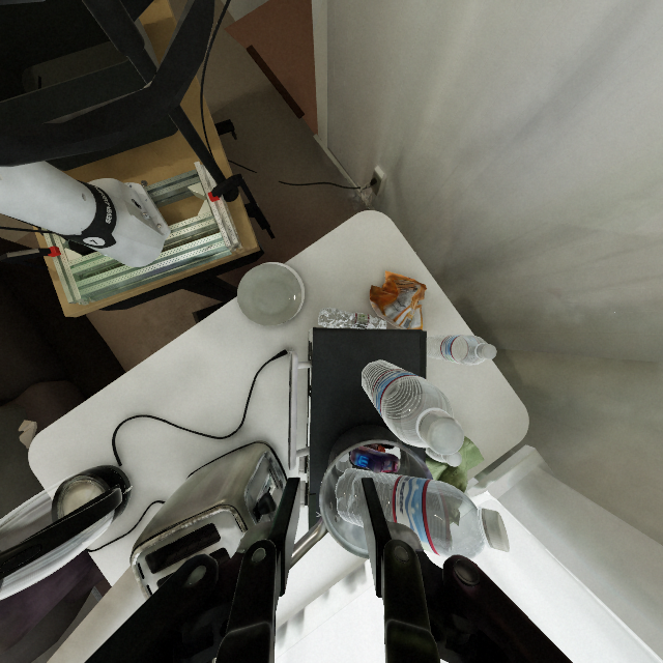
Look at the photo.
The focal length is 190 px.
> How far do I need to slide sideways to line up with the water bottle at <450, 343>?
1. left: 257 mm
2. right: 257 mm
2
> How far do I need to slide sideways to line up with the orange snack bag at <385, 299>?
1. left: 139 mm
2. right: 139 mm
2
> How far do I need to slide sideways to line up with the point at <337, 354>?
Right: 11 mm
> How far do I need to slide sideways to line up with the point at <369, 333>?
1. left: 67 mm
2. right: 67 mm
2
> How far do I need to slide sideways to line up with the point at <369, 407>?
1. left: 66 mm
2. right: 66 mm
2
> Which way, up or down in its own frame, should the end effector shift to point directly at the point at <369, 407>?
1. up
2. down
2
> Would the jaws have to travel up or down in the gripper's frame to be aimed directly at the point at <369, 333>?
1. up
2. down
1
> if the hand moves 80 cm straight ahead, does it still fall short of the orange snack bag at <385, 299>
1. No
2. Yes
1
